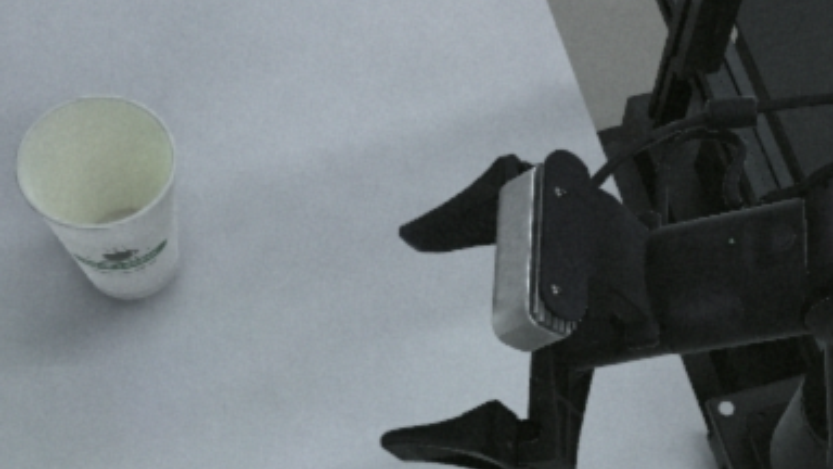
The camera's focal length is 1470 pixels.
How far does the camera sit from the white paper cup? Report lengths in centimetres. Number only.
90

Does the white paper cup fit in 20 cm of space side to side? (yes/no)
Yes.

